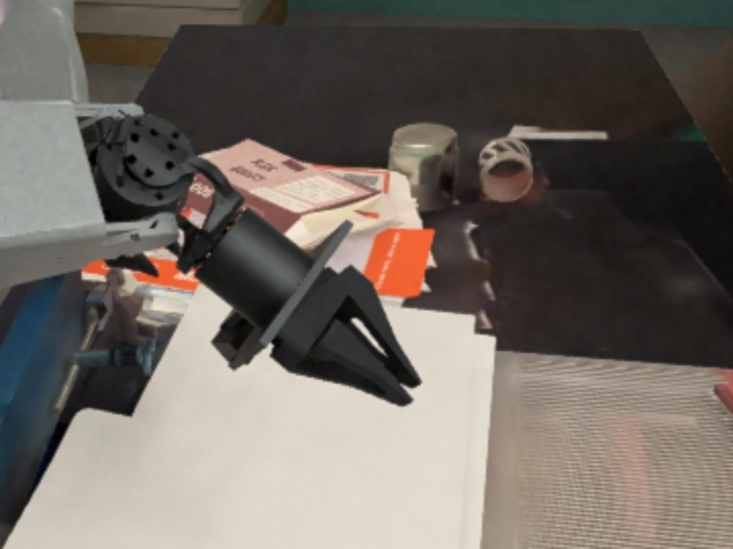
Need depth of the point at 192,160 from the camera. Give it in centimeters.
Answer:
Roughly 59.5 centimetres from the viewpoint.
distance from the point at 517,396 to the point at 192,160? Give it in centimeters.
Answer:
Somewhere around 57.1 centimetres.
From where this photo was taken, how far away is the point at 517,396? Give it in centimeters.
Answer:
Around 107.2 centimetres.
Compare the depth of the point at 278,527 and the point at 9,219; which is closer to the camera?
Answer:
The point at 9,219, by the look of it.
Of the point at 131,113 and the point at 13,219, which is a longer way from the camera?
Answer:
The point at 131,113 sits farther back.
How far is the point at 239,272 from where the picture was taken? Give it in centimeters.
Answer:
Around 60.7 centimetres.
Using depth, how far is the point at 239,272 from the point at 13,219? Give it in centimeters.
Answer:
Close to 14.4 centimetres.
